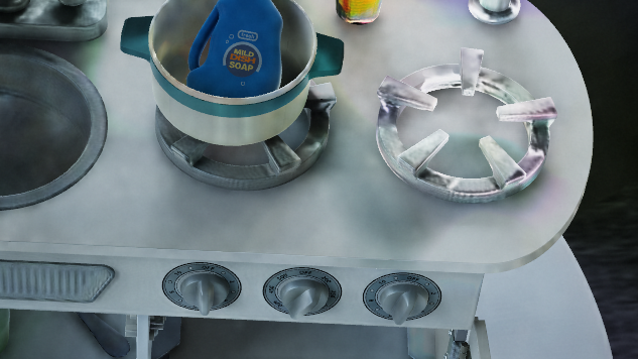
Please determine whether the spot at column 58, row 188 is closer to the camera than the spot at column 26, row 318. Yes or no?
Yes.
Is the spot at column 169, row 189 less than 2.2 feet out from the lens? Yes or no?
No.
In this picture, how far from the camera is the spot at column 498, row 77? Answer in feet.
Roughly 5.2 feet.
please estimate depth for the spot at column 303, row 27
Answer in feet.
Roughly 5.0 feet.
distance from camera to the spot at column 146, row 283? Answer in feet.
Roughly 5.0 feet.
